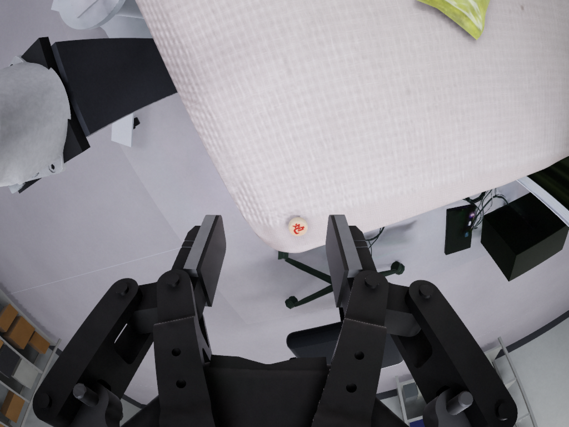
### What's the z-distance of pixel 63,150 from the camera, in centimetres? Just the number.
26.8

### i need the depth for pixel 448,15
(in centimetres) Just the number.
18.9

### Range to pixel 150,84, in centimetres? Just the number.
43.5

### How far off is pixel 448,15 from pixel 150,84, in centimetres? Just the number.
49.3

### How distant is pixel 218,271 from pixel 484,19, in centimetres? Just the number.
34.8

